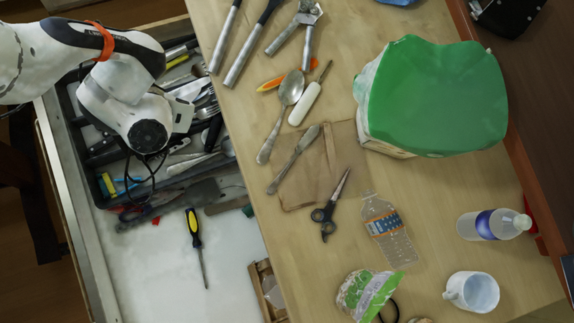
How about the green topped container located at (425,98), does it exceed 670 millimetres across? (Y/N)
N.
Which one is closer to the lens, the yellow handled utensil located at (183,58) or the brown paper located at (313,180), in this image?
The brown paper.
Depth comparison between the white handled peeler located at (310,90) and the green topped container located at (425,98): which is farther?
The white handled peeler.
For this image, determine the depth of the steel spoon located at (295,87). Use millimetres.
1149 millimetres.
